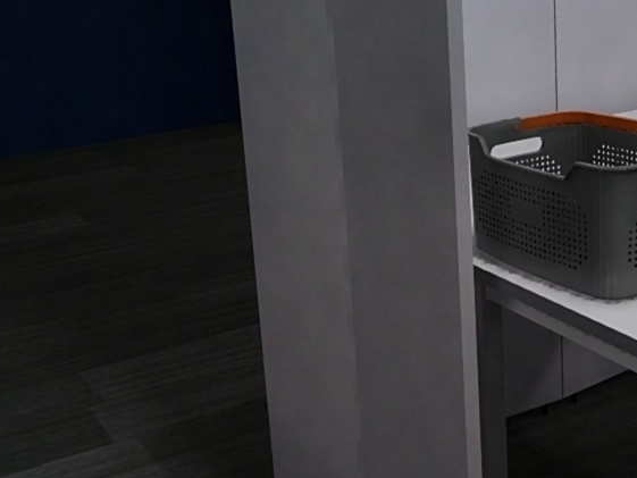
From where the picture was taken, the grey perforated basket at pixel (571, 150) is about 6.0ft away.
The point at (416, 5) lies at roughly 5.1ft from the camera.
By my estimate, the point at (221, 472) is 8.8ft from the camera.
Between the point at (436, 450) and the point at (622, 201), the one lying at greater depth is the point at (436, 450).
From where the picture was taken, the point at (419, 125) is about 5.3ft away.
